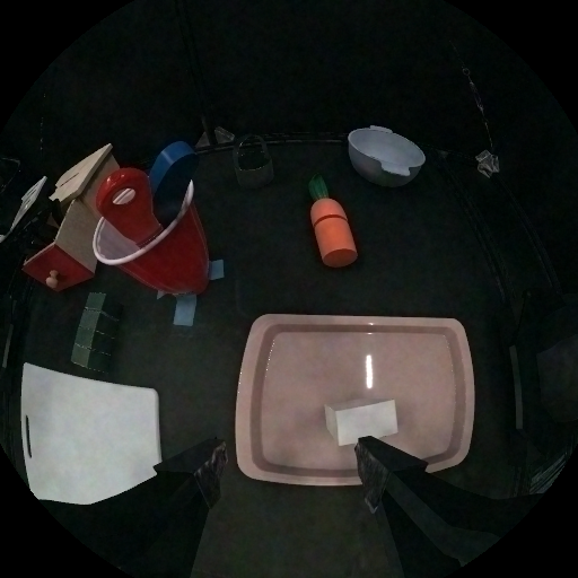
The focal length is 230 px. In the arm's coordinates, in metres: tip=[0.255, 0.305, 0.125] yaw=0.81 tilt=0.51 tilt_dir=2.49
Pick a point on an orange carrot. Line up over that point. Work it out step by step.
Orange carrot: pixel (320, 210)
Where the gripper would land: (297, 419)
Gap right in the picture: about 0.026 m
Gap up in the picture: about 0.199 m
Picture right, in the arm's axes = (cos(yaw), sin(yaw)) = (cos(0.81), sin(0.81)) = (0.689, 0.724)
Picture up, in the arm's axes = (-sin(yaw), cos(yaw)) = (-0.724, 0.689)
Move = gap right * picture right + gap up * picture up = 0.026 * (0.689, 0.724) + 0.199 * (-0.724, 0.689) = (-0.126, 0.156) m
Target = tip + move = (0.255, 0.305) + (-0.126, 0.156) = (0.129, 0.461) m
Length of the move = sqrt((-0.126)^2 + 0.156^2) = 0.201 m
Lined up before moving (within 0.02 m)? 0.201 >= 0.02, so no
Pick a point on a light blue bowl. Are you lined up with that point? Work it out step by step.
Light blue bowl: pixel (390, 149)
Where the gripper would land: (297, 419)
Gap right in the picture: about 0.167 m
Gap up in the picture: about 0.380 m
Picture right, in the arm's axes = (cos(yaw), sin(yaw)) = (cos(0.81), sin(0.81)) = (0.689, 0.724)
Picture up, in the arm's axes = (-sin(yaw), cos(yaw)) = (-0.724, 0.689)
Move = gap right * picture right + gap up * picture up = 0.167 * (0.689, 0.724) + 0.380 * (-0.724, 0.689) = (-0.160, 0.383) m
Target = tip + move = (0.255, 0.305) + (-0.160, 0.383) = (0.095, 0.688) m
Length of the move = sqrt((-0.160)^2 + 0.383^2) = 0.415 m
Lined up (within 0.02 m)? 0.415 >= 0.02, so no
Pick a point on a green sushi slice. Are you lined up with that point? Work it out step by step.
Green sushi slice: pixel (77, 357)
Where the gripper would land: (297, 419)
Gap right in the picture: about -0.242 m
Gap up in the picture: about 0.028 m
Picture right, in the arm's axes = (cos(yaw), sin(yaw)) = (cos(0.81), sin(0.81)) = (0.689, 0.724)
Picture up, in the arm's axes = (-sin(yaw), cos(yaw)) = (-0.724, 0.689)
Move = gap right * picture right + gap up * picture up = -0.242 * (0.689, 0.724) + 0.028 * (-0.724, 0.689) = (-0.187, -0.156) m
Target = tip + move = (0.255, 0.305) + (-0.187, -0.156) = (0.068, 0.149) m
Length of the move = sqrt((-0.187)^2 + (-0.156)^2) = 0.244 m
Lined up (within 0.02 m)? 0.244 >= 0.02, so no
